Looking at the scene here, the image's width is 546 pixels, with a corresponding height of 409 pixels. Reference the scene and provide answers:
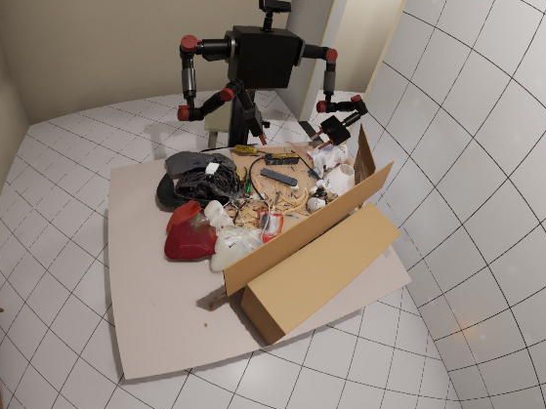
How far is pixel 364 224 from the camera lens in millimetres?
838

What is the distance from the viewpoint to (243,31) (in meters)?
0.976

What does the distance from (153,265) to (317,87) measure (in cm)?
258.9

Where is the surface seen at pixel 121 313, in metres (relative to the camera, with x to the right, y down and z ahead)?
(-0.496, 0.357, 0.690)

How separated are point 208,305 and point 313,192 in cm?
66.6

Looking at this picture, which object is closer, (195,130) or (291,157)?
(291,157)

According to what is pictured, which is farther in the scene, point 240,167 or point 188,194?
point 240,167

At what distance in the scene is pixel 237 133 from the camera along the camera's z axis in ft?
5.796

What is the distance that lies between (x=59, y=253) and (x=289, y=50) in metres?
2.051

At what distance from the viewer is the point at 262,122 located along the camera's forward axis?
107.8 cm

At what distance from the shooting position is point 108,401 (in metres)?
0.962

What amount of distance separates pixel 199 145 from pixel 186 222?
1705 millimetres

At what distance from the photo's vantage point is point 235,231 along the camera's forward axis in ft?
2.951

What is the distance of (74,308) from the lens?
1.247m

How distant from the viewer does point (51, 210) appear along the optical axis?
1.631 meters

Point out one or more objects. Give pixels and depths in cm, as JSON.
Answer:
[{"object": "dark red plastic bag", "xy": [189, 247], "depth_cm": 81.3}, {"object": "white plastic bag", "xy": [249, 240], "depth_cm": 89.5}, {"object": "black plastic bag", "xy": [185, 158], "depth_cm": 111.0}, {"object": "cardboard sheet", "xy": [269, 188], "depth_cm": 114.5}, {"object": "cardboard carton", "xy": [367, 231], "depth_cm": 82.1}]

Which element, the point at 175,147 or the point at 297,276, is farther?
the point at 175,147

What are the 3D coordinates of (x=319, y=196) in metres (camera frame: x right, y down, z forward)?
(0.211, -0.035, 1.148)
